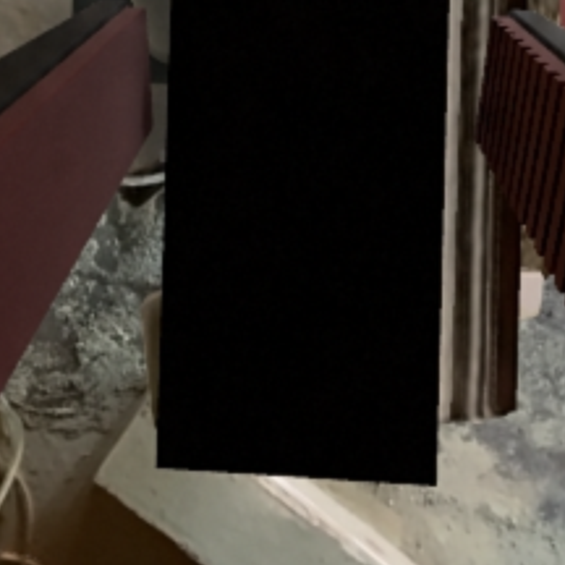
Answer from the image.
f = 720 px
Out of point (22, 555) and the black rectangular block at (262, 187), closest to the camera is the black rectangular block at (262, 187).
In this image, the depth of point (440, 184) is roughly 0.112 m.
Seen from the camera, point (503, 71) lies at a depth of 0.104 m.
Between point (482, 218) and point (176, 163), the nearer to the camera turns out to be point (176, 163).
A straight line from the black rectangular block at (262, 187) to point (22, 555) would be 1.243 m long.
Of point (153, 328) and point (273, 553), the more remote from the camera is point (273, 553).
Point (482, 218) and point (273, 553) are 1.084 m apart.
